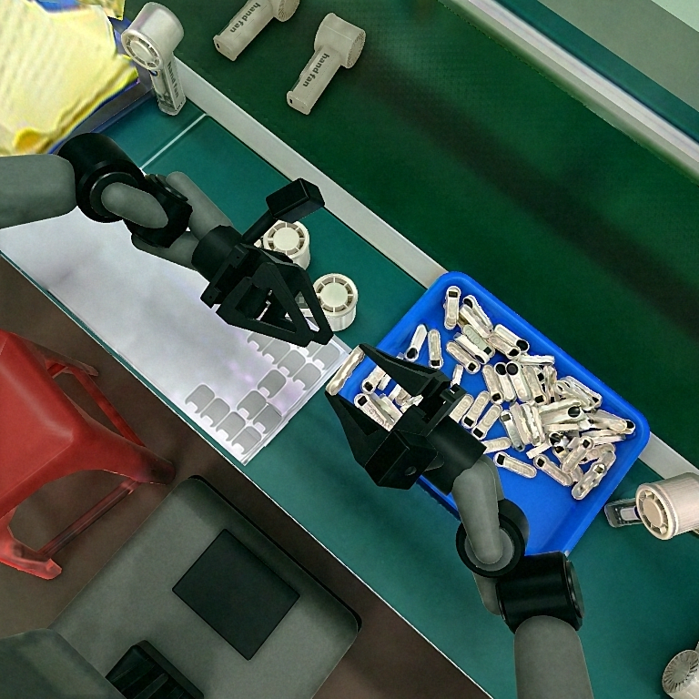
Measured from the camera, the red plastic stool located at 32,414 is 103.1 centimeters away.
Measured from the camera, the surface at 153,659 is 110.8 centimeters away.
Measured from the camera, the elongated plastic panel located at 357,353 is 57.9 centimeters away.
